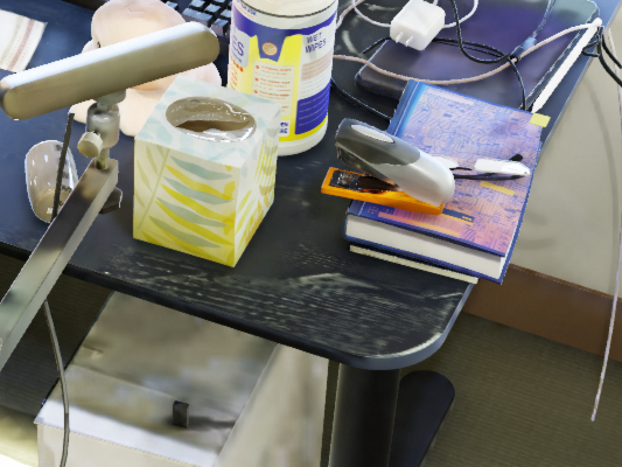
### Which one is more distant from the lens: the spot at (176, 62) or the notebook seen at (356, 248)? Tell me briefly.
The notebook seen at (356, 248), by depth.

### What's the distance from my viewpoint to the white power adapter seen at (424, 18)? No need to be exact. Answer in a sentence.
It's roughly 2.7 m from the lens.

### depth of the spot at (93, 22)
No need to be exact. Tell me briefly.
2.6 m from the camera.

